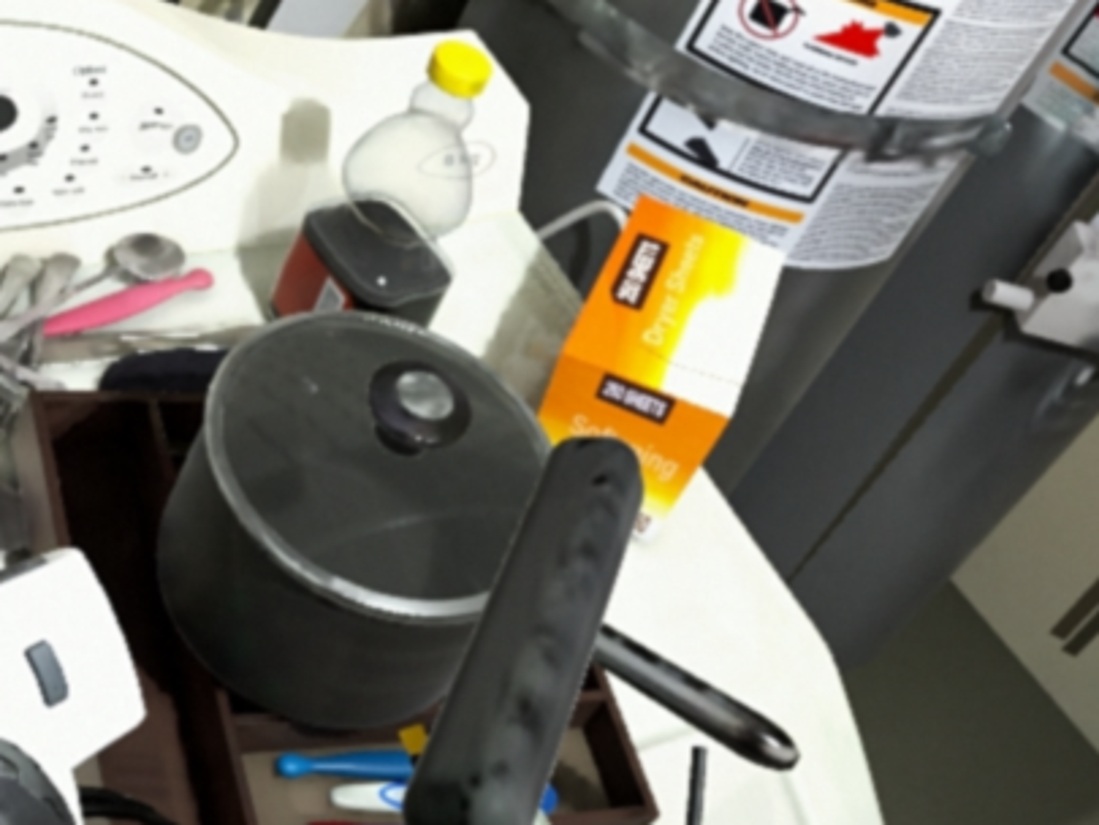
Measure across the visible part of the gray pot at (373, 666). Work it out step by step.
Real size: about 17.2 cm
Opposite edges: (160, 519), (433, 704)
Apparent size = sqrt((433 - 160)^2 + (704 - 519)^2) = 330 px
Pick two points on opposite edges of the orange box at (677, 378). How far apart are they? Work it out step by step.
Real size: about 11.2 cm
Opposite edges: (572, 326), (735, 407)
Apparent size = sqrt((735 - 572)^2 + (407 - 326)^2) = 182 px
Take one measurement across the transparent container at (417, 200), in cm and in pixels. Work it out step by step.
Real size: about 8.2 cm
Opposite edges: (342, 168), (463, 221)
Apparent size = sqrt((463 - 342)^2 + (221 - 168)^2) = 132 px
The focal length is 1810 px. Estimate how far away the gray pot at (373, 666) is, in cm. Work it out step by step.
Depth = focal length * real size / apparent size = 1810 * 17.2 / 330 = 94.3 cm
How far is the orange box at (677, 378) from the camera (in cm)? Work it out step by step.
Depth = focal length * real size / apparent size = 1810 * 11.2 / 182 = 111.4 cm
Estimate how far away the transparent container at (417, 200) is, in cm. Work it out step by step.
Depth = focal length * real size / apparent size = 1810 * 8.2 / 132 = 112.4 cm
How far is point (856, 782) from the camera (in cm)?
115.6
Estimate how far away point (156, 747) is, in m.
0.952
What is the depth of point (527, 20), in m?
1.533
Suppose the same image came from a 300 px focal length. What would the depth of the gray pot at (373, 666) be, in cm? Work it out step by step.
Depth = focal length * real size / apparent size = 300 * 17.2 / 330 = 15.6 cm
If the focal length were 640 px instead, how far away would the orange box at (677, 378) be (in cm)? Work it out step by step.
Depth = focal length * real size / apparent size = 640 * 11.2 / 182 = 39.4 cm
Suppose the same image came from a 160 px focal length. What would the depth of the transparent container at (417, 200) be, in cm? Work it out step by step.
Depth = focal length * real size / apparent size = 160 * 8.2 / 132 = 9.9 cm
